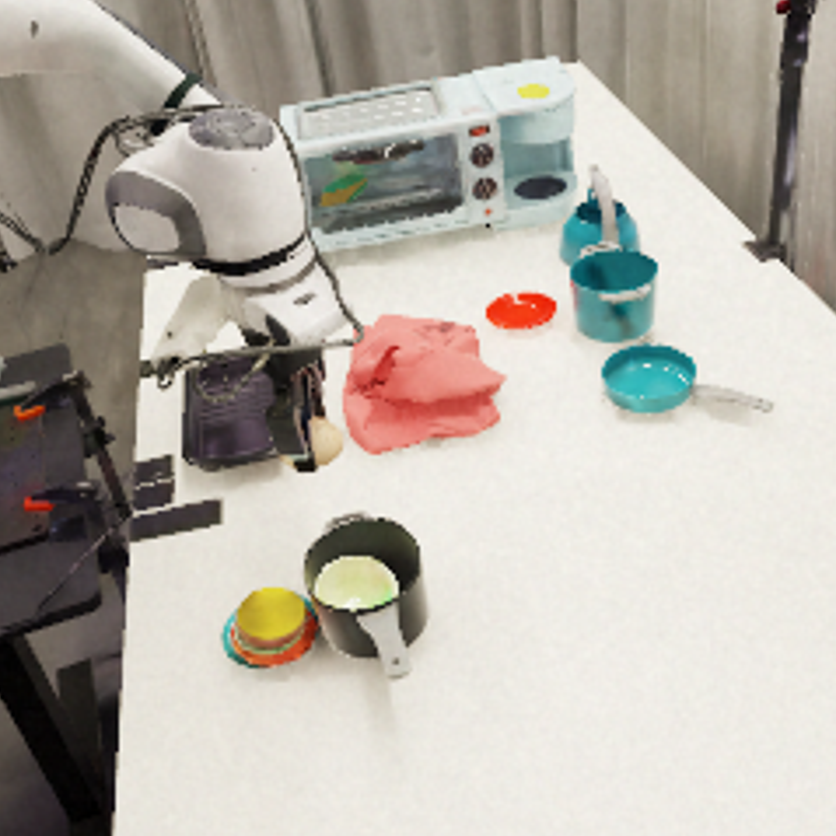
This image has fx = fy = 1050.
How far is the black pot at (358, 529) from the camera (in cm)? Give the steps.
True size ≈ 14.9 cm
Opposite edges: (353, 511), (377, 656)
Size in pixels = sqrt((377 - 353)^2 + (656 - 511)^2) = 147 px
Distance = focal length * true size / size in pixels = 1050 * 14.9 / 147 = 106.4 cm
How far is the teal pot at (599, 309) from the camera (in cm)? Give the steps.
True size ≈ 11.0 cm
Opposite edges: (570, 292), (657, 292)
Size in pixels = 657 - 570 = 87 px
Distance = focal length * true size / size in pixels = 1050 * 11.0 / 87 = 132.8 cm
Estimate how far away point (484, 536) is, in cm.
112.2
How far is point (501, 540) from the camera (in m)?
1.115
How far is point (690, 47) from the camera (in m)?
2.323
